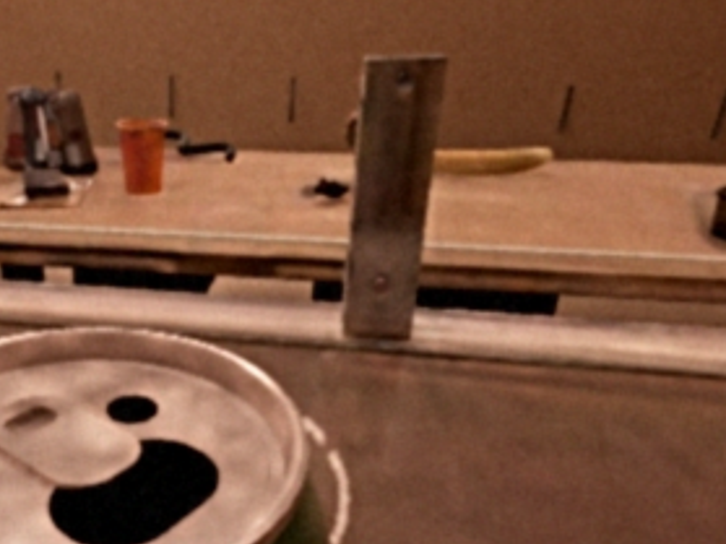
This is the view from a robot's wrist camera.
Q: If I'm looking through this camera, how far away is the green soda can at (24, 493)? Answer in centimetres. Answer in a sentence.
A: The green soda can at (24, 493) sits 7.0 cm from the camera.
Q: Give the depth of the surface at (383, 126) relative to the camera. Answer in centimetres. Tell me briefly.
A: The scene depth at the surface at (383, 126) is 44.2 cm.
Q: which is nearer, the surface at (349, 287) or the surface at (230, 212)
Answer in a sentence.
A: Between the surface at (349, 287) and the surface at (230, 212), the one that comes first in depth is the surface at (349, 287).
Q: Between the surface at (230, 212) and the green soda can at (24, 493), what's the distance? Answer in centimetres. Answer in a sentence.
A: distance from the surface at (230, 212) to the green soda can at (24, 493) is roughly 83.9 cm
Q: What's the distance between the surface at (383, 126) and the surface at (349, 287)? Answer in centimetres. Answer in a sentence.
A: Going straight from the surface at (383, 126) to the surface at (349, 287) covers 10.2 cm.
Q: I'd like the distance from the camera to the surface at (240, 305). Answer in centimetres. Answer in a sentence.
A: The image puts the surface at (240, 305) at a depth of 52.2 cm.
Q: depth from camera for the surface at (110, 308)
Answer in centimetres. Answer in a sentence.
A: From where the picture was taken, the surface at (110, 308) is about 49.3 cm away.
